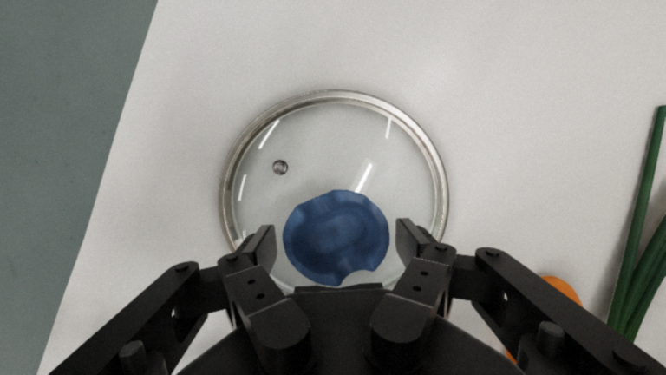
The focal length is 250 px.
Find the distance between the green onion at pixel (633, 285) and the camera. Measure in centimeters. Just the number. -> 19.8
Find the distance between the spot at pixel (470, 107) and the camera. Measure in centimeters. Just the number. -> 18.0
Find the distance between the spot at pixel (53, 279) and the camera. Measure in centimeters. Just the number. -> 103.8
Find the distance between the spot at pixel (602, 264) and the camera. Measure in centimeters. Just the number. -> 21.1
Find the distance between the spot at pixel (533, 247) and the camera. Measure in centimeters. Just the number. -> 20.7
